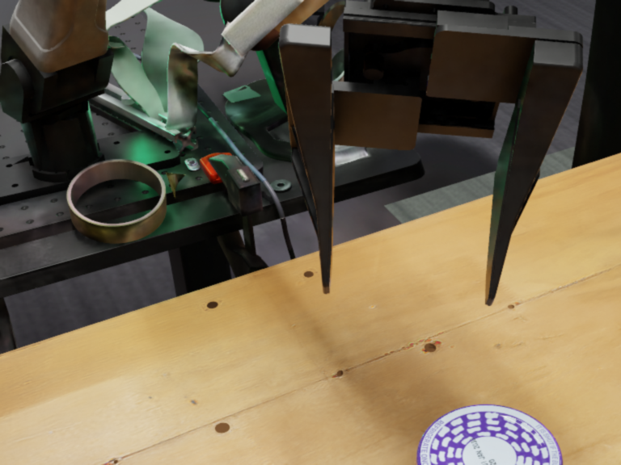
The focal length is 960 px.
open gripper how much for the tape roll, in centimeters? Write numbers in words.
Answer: Eight centimetres.
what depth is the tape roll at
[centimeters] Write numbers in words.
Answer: Eighty-two centimetres.
